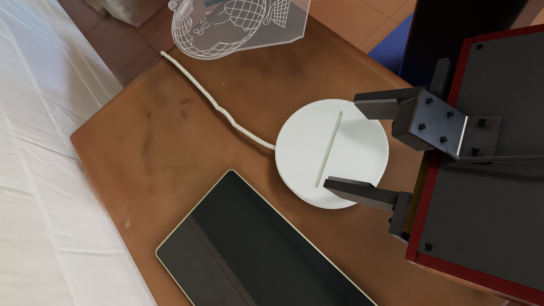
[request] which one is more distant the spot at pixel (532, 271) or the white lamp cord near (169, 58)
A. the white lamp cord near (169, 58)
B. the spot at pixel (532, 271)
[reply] A.
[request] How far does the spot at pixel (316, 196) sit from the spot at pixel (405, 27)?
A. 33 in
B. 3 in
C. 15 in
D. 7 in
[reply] A.
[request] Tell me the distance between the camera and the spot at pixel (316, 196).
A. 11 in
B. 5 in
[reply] A.
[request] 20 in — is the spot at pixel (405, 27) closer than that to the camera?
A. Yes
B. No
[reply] B.
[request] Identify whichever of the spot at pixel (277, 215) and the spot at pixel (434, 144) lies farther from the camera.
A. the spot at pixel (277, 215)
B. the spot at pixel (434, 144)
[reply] A.
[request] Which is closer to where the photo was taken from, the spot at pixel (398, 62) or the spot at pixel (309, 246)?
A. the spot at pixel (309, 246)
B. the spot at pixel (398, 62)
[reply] A.
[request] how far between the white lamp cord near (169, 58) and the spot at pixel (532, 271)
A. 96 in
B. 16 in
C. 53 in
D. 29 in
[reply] B.
